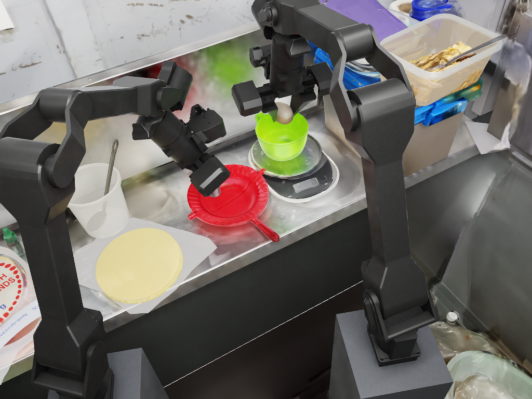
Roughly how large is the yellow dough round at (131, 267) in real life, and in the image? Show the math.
True size ≈ 15.4 cm
Opposite edges: (98, 284), (177, 244)
Apparent size = √((177 - 98)² + (284 - 244)²) = 89 px
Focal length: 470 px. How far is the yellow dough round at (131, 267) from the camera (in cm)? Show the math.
Depth = focal length × true size / apparent size = 470 × 15.4 / 89 = 81.3 cm
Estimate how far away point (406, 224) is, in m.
0.60
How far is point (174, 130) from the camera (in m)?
0.77
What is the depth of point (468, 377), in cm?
123.2
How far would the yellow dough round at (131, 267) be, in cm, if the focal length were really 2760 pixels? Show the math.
Depth = focal length × true size / apparent size = 2760 × 15.4 / 89 = 477.6 cm
